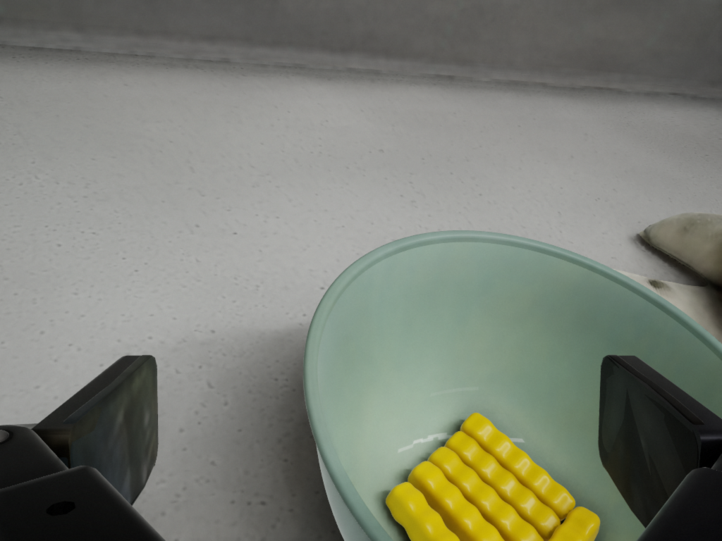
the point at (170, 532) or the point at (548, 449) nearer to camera the point at (170, 532)
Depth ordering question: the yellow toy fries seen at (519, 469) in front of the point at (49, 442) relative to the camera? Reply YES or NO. NO
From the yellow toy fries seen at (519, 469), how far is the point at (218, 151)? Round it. 27 centimetres
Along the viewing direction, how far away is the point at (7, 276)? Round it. 31 centimetres
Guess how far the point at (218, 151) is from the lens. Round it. 43 centimetres
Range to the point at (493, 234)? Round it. 27 centimetres
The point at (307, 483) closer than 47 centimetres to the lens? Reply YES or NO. YES
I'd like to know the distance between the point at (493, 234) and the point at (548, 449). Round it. 10 centimetres
